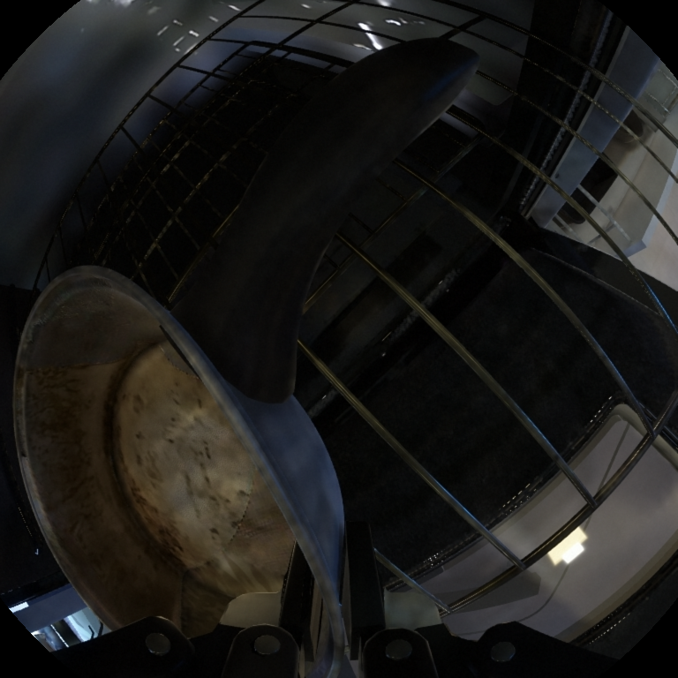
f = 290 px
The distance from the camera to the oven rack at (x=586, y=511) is 7.2 centimeters.
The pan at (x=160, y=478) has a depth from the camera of 11.6 centimeters.
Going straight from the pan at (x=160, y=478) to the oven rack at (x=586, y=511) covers 19.2 centimeters.
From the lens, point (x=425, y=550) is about 19.4 centimeters away.
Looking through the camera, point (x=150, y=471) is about 11.8 centimeters away.
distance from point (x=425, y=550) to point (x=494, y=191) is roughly 38.9 centimeters
